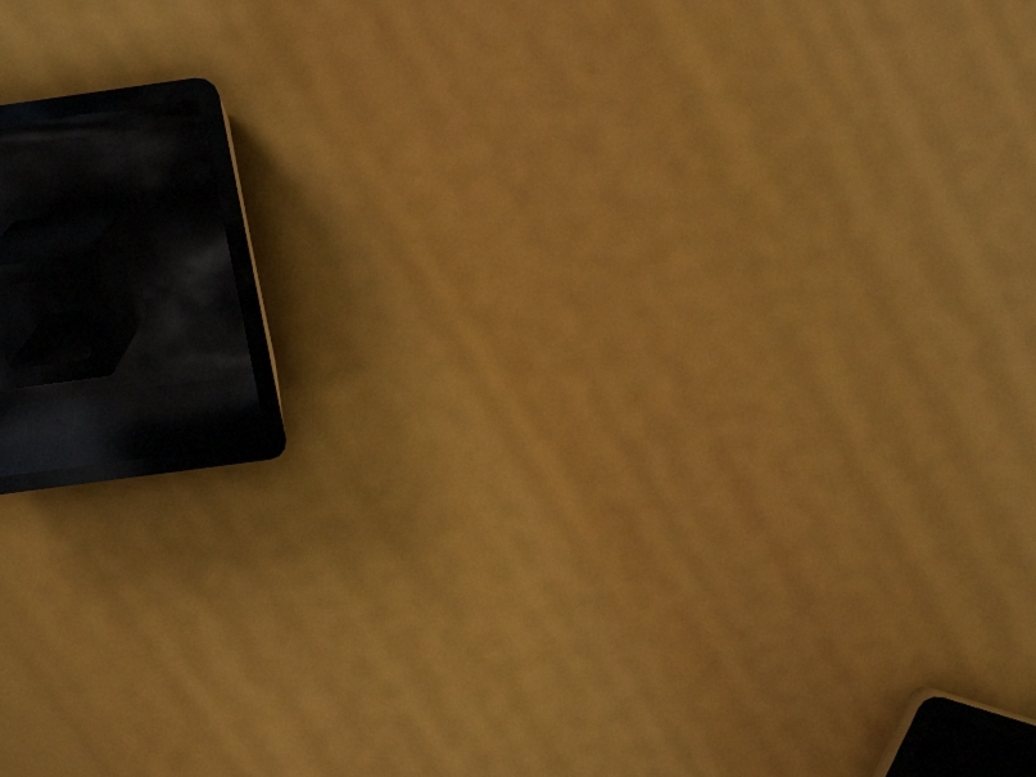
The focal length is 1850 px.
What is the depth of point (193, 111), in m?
0.083
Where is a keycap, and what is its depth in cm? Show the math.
Location: (27, 266)
Edge pixels: (23, 101), (78, 484)
Size in the image = sqrt((78 - 23)^2 + (484 - 101)^2) = 387 px
True size: about 1.8 cm
Distance = focal length * true size / size in the image = 1850 * 1.8 / 387 = 8.6 cm
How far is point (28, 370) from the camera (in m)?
0.081
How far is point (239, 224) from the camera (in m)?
0.083
